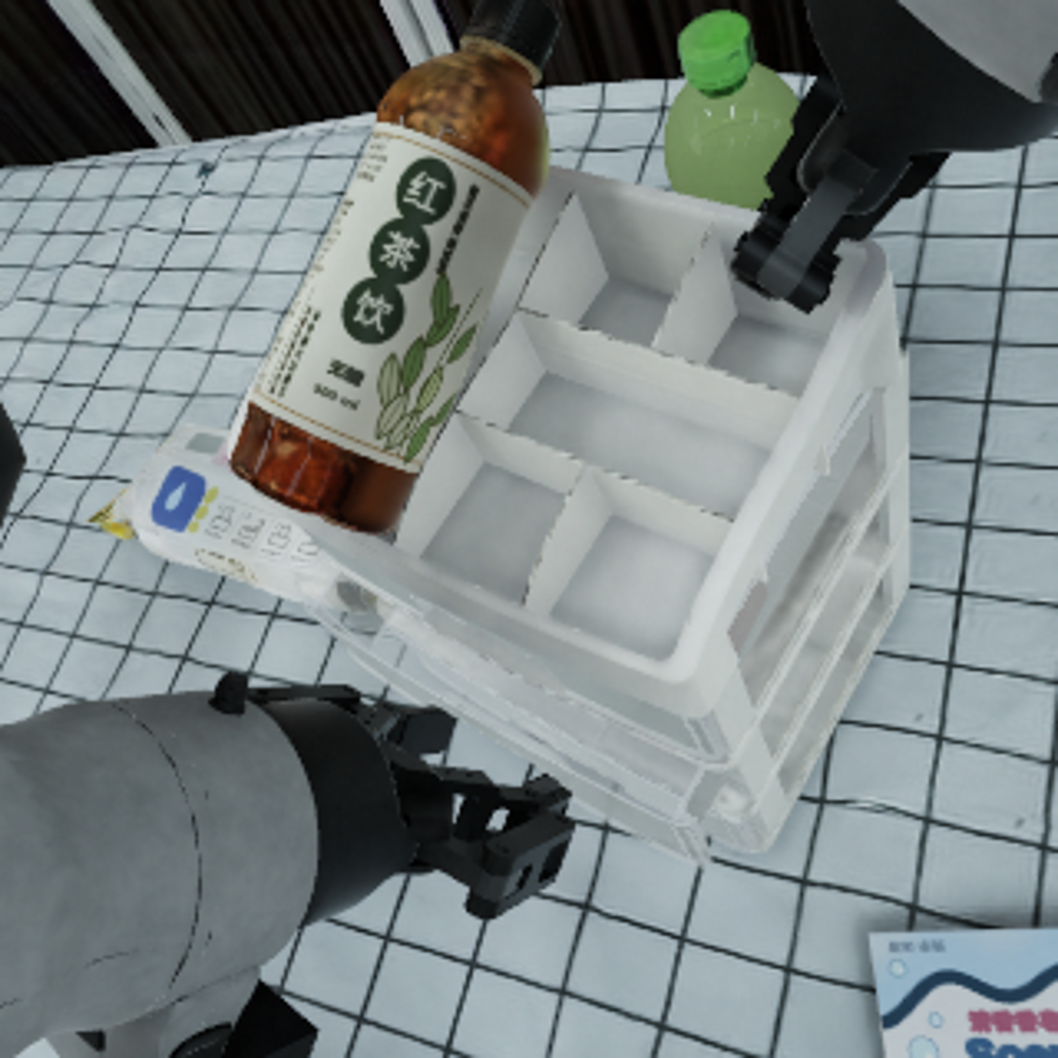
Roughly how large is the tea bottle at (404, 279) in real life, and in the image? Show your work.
True size ~ 17.5 cm
Endpoints: (302, 512), (508, 46)
Size in the image = sqrt((508 - 302)**2 + (512 - 46)**2) = 510 px
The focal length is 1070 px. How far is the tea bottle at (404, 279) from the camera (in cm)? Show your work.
Distance from the camera = focal length * true size / size in the image = 1070 * 17.5 / 510 = 36.7 cm
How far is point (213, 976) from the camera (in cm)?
29.6
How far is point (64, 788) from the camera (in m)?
0.259
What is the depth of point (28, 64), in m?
1.260
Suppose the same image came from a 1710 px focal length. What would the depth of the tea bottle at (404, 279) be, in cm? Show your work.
Distance from the camera = focal length * true size / size in the image = 1710 * 17.5 / 510 = 58.7 cm
